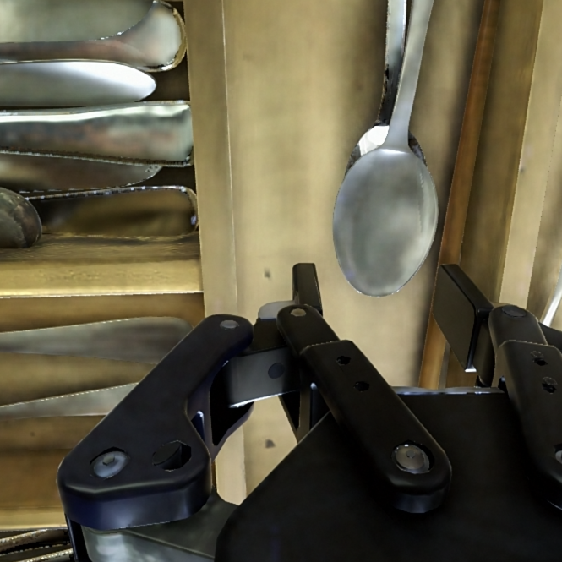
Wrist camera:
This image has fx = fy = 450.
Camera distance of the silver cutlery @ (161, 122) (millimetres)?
152
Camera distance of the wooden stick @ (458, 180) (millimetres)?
161
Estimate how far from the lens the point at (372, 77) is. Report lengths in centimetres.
15.7
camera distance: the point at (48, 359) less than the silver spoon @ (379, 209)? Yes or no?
No.
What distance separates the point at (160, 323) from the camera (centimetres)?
18.3
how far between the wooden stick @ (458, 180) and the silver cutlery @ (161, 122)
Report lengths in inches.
4.1
